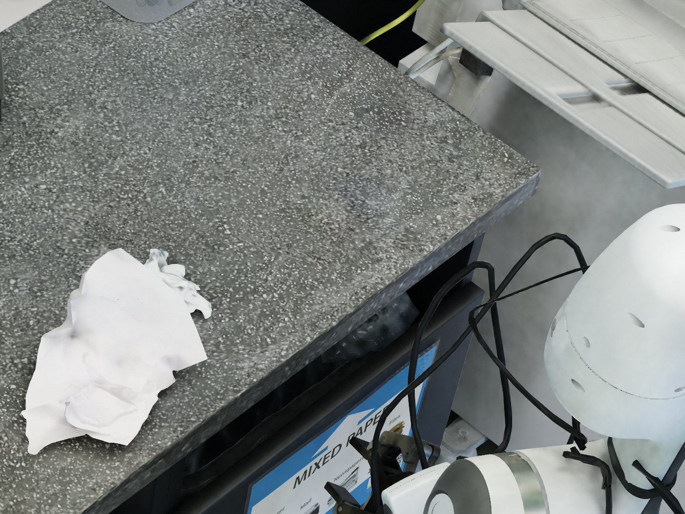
What depth would a depth sensor at the camera report for the white crumpled paper seen at (76,359)? No need to be exact. Write numbers in words.
Answer: one hundred eighty-five centimetres
How do the surface at (200,48) and the surface at (507,288) compare, which is closer to the camera?
Answer: the surface at (200,48)
Checking: how far is the surface at (66,176) from my camera right now? No need to be exact. Write numbers in words.
Answer: two hundred three centimetres
How far back from the lens is the surface at (341,346)? No need to be exact. Write numbers in words.
Answer: two hundred twenty-one centimetres
